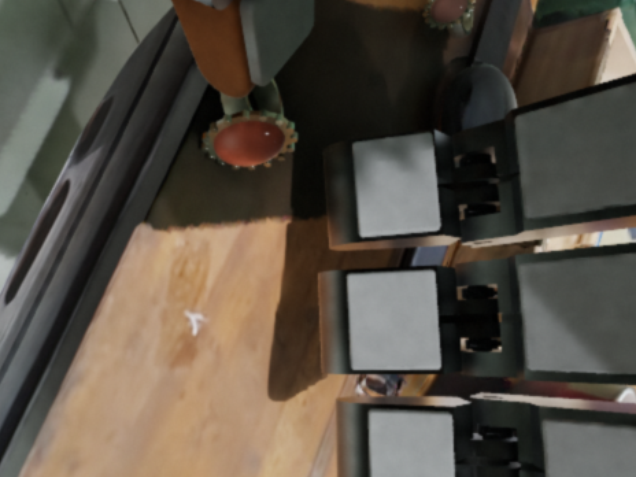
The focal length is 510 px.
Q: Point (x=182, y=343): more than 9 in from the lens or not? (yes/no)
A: No.
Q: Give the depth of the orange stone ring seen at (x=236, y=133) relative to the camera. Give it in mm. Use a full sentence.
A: The distance between the lens and the orange stone ring seen at (x=236, y=133) is 127 mm.
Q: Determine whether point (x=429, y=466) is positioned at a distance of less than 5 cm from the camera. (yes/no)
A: No.
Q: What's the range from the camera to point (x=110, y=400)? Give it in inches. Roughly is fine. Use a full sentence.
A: Point (x=110, y=400) lies at roughly 5 in from the camera.
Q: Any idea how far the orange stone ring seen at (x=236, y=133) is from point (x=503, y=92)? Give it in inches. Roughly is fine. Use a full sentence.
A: The distance separating the orange stone ring seen at (x=236, y=133) and point (x=503, y=92) is roughly 5 in.
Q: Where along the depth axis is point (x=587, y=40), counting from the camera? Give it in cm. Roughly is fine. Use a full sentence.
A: The z-distance from the camera to point (x=587, y=40) is 24 cm.
